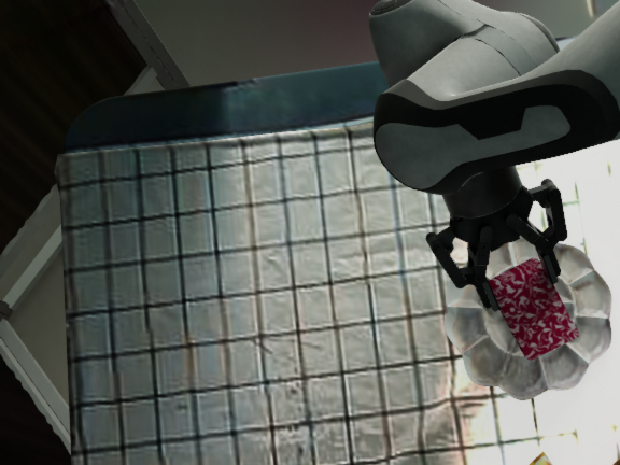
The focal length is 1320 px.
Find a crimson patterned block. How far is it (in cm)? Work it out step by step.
Pixel: (538, 297)
Endpoints: (511, 268), (553, 348)
Size in pixels = sqrt((553 - 511)^2 + (348 - 268)^2) = 90 px
True size ≈ 9.2 cm
Distance from the camera = focal length * true size / size in pixels = 1320 * 9.2 / 90 = 134.9 cm
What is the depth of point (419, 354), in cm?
136.9
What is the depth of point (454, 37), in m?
1.107
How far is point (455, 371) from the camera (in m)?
1.362
